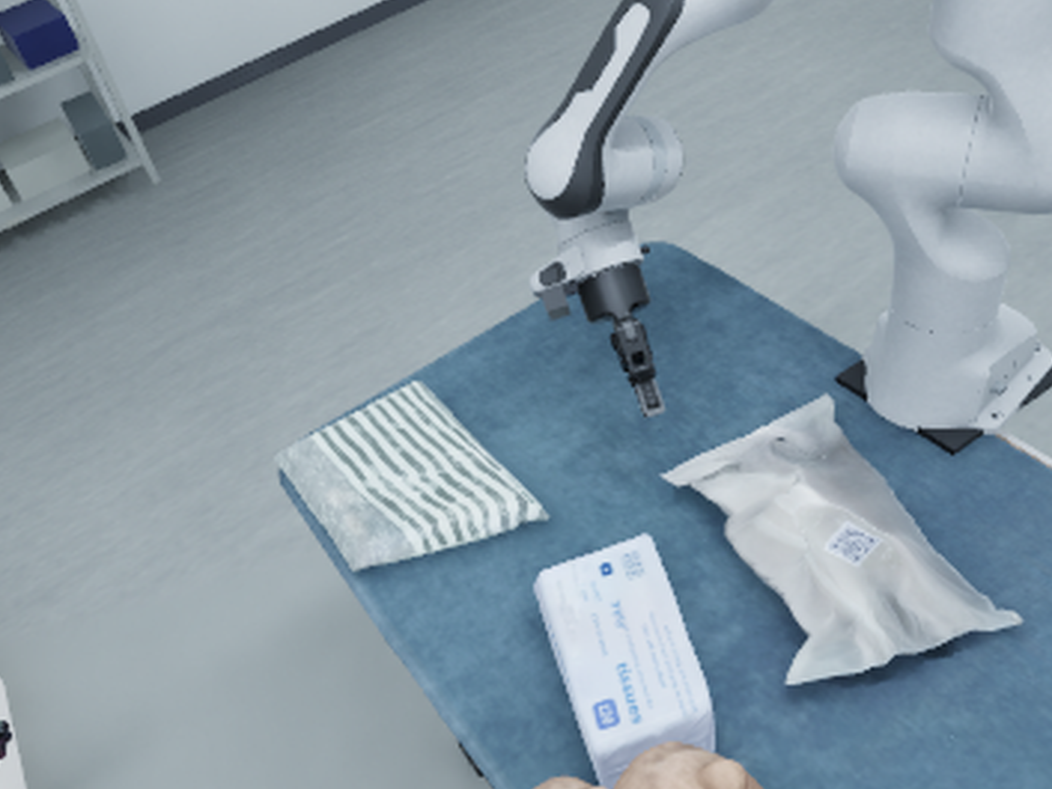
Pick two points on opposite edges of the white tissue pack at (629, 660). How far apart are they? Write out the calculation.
Real size ≈ 12.4 cm
Opposite edges: (566, 683), (688, 640)
Size in the image = √((688 - 566)² + (683 - 640)²) = 129 px
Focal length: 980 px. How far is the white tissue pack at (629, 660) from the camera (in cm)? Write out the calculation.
Depth = focal length × real size / size in the image = 980 × 12.4 / 129 = 94.2 cm
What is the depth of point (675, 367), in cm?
132.1
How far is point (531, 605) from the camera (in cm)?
109.7
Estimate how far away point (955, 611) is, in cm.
94.7
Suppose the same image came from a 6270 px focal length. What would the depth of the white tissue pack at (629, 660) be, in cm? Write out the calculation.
Depth = focal length × real size / size in the image = 6270 × 12.4 / 129 = 602.7 cm
